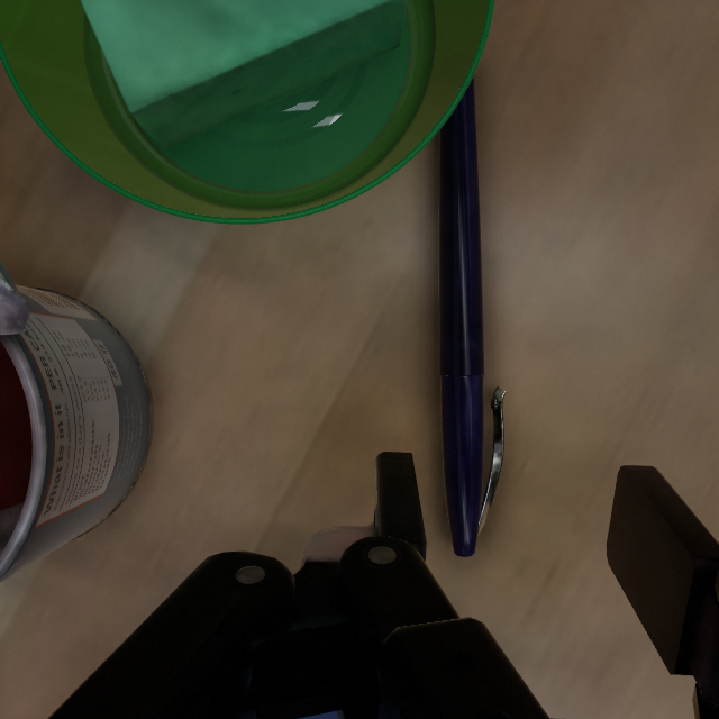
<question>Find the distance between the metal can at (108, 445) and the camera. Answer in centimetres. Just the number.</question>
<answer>20.0</answer>
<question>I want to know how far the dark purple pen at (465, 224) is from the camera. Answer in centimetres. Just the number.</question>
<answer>23.1</answer>
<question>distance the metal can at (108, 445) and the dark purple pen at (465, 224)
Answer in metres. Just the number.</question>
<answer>0.111</answer>
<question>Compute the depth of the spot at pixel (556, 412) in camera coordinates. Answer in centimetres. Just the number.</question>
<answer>24.3</answer>
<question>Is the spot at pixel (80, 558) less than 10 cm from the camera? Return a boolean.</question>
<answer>False</answer>
